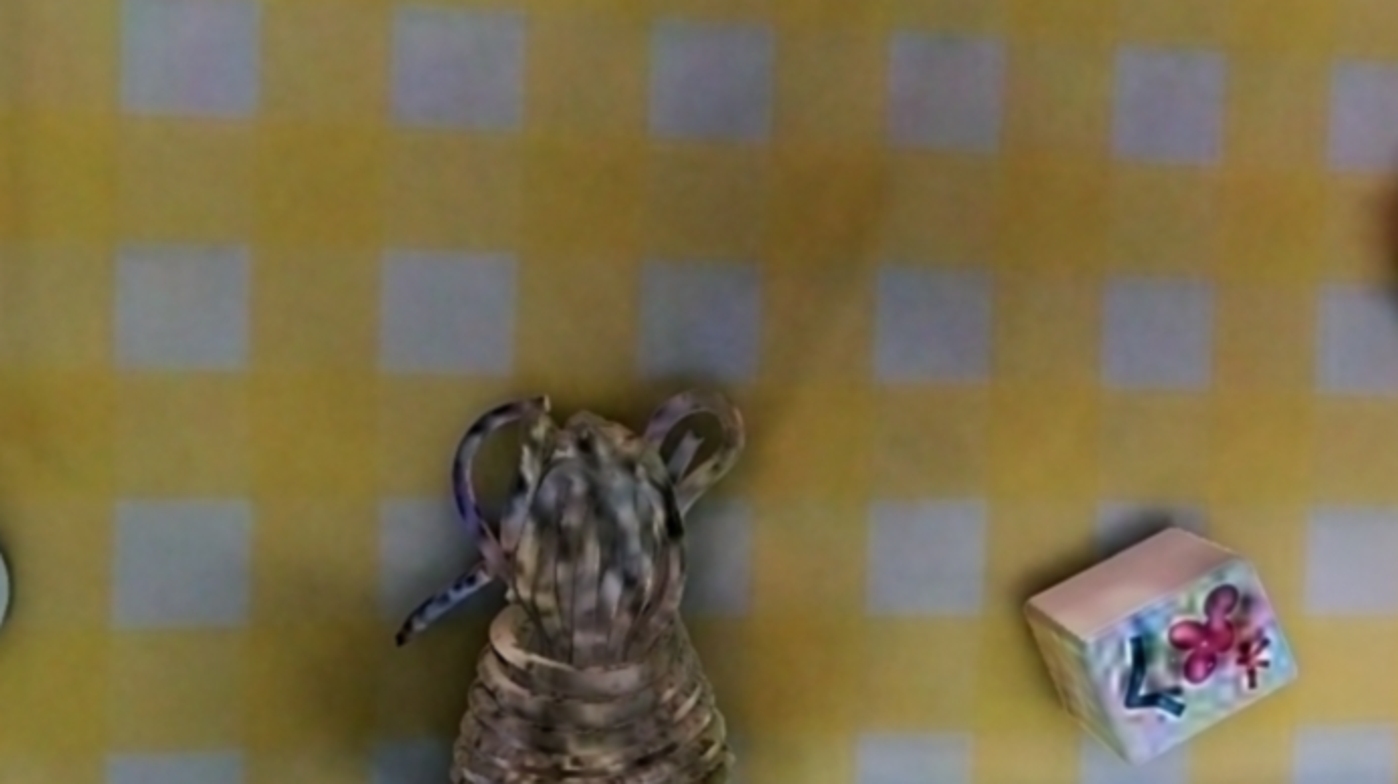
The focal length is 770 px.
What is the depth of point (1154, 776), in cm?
18.4
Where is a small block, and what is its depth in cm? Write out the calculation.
Pixel: (1148, 603)
Edges: (1059, 694), (1264, 591)
Apparent span = sqrt((1264 - 1059)^2 + (694 - 591)^2) = 229 px
Real span ≈ 4.7 cm
Depth = focal length * real span / apparent span = 770 * 4.7 / 229 = 15.8 cm
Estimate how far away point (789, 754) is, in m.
0.176
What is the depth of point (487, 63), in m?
0.167
